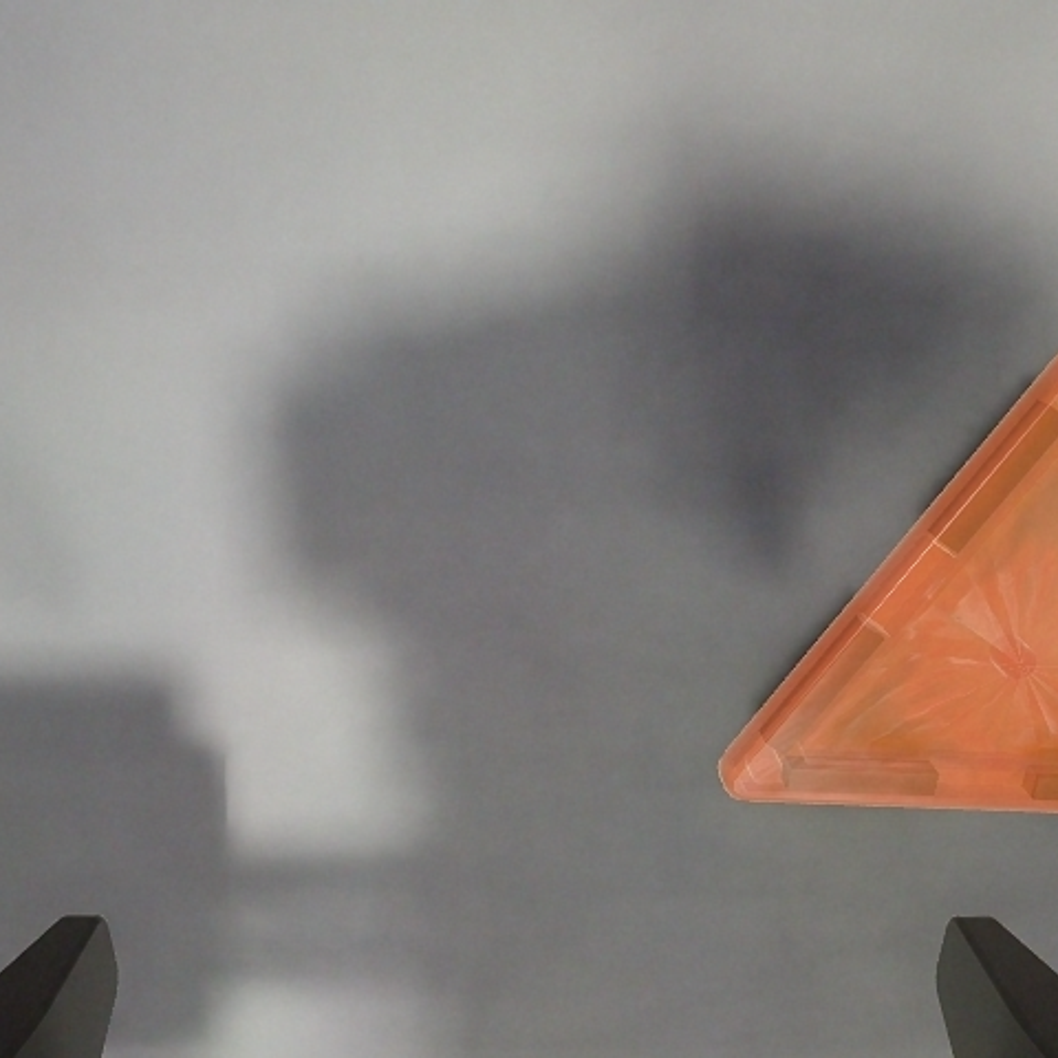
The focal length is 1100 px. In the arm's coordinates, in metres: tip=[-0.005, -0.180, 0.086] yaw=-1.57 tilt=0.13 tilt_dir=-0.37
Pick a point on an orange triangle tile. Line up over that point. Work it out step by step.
Orange triangle tile: at (1026, 609)
Where the gripper would land: (511, 759)
Offset right in the image: about 0.065 m
Offset up in the image: about 0.023 m
Image right, in the arm's axes = (cos(yaw), sin(yaw)) = (cos(-1.57), sin(-1.57)) = (0.001, -1.000)
Image up, in the arm's axes = (-sin(yaw), cos(yaw)) = (1.000, 0.001)
Move = offset right * image right + offset up * image up = 0.065 * (0.001, -1.000) + 0.023 * (1.000, 0.001) = (0.023, -0.065) m
Target = tip + move = (-0.005, -0.180) + (0.023, -0.065) = (0.018, -0.245) m
Length of the move = sqrt(0.023^2 + (-0.065)^2) = 0.069 m
Lined up to begin with (within 0.02 m)? 0.069 >= 0.02, so no
